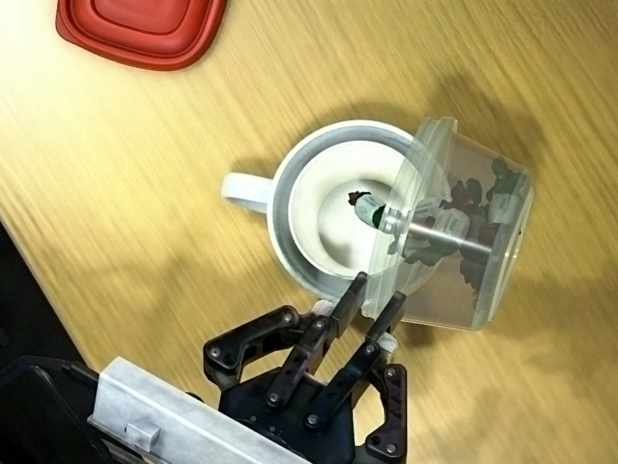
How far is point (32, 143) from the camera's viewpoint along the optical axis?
1528mm

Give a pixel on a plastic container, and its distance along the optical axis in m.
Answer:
[442, 190], 1.272 m

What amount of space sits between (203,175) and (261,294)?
0.091 meters

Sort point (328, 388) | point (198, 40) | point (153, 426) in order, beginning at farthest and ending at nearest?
point (198, 40) → point (328, 388) → point (153, 426)

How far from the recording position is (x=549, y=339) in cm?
150.0

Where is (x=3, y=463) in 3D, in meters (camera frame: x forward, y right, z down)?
(2.156, -0.296, 0.224)

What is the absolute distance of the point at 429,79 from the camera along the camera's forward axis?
1516 millimetres

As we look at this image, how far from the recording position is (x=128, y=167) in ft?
4.997

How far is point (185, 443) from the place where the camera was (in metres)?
1.142

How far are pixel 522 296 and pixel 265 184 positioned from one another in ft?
0.649

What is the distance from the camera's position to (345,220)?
1496 mm

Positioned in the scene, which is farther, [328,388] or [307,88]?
[307,88]

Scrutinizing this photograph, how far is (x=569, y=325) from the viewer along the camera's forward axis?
1.500 metres

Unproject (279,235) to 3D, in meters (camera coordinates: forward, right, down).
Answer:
(1.462, -0.020, 0.002)

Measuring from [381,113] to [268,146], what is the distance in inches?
3.16

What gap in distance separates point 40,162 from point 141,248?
92 millimetres

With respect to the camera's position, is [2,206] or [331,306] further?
[2,206]

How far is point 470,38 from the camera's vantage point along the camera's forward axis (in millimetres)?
1517
